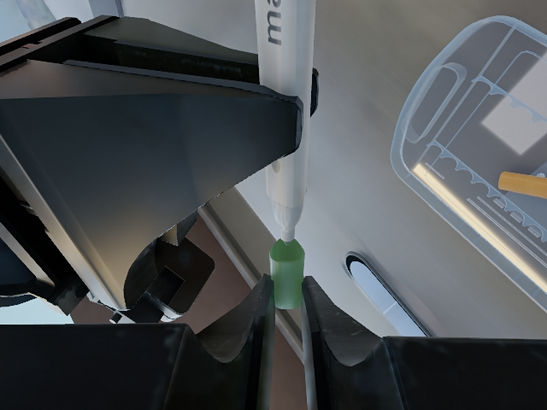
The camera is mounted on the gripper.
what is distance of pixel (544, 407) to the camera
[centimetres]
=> 2.6 cm
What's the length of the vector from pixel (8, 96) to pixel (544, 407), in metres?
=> 0.105 m
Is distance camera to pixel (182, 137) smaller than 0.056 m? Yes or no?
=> No
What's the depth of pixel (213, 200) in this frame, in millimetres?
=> 466 mm
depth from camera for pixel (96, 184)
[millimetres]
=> 96 mm
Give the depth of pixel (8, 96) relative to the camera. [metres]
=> 0.079 m
